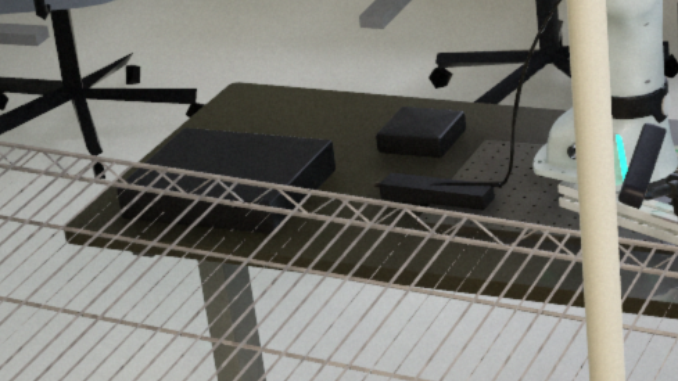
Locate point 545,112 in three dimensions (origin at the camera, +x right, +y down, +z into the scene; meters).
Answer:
(0.354, -0.133, 3.769)

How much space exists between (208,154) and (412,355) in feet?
3.322

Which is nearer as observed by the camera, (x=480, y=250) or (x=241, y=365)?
(x=480, y=250)

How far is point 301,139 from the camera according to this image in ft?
11.946

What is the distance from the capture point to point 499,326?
14.941 ft

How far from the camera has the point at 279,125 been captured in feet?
12.618

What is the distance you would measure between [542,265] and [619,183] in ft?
0.582

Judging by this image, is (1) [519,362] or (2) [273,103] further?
(1) [519,362]

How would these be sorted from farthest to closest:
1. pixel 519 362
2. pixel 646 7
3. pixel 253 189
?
pixel 519 362 → pixel 253 189 → pixel 646 7

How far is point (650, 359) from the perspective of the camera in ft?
14.329

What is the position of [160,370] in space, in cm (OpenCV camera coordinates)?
(-36.8, 37.1, 454.2)

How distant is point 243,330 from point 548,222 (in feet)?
2.414

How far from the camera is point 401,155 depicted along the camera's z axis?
367.7 cm

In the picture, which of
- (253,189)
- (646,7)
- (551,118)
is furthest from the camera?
(551,118)

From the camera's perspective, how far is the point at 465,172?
3.563 meters

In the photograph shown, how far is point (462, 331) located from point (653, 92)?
4.433 ft

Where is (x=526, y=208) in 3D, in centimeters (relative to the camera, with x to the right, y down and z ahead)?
(29.1, 2.8, 342.2)

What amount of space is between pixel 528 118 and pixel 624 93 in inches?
19.05

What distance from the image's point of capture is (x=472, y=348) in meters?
4.484

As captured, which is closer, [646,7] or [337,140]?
[646,7]

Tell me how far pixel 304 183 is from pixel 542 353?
1064mm

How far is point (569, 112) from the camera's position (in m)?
3.389

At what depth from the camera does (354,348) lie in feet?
14.886
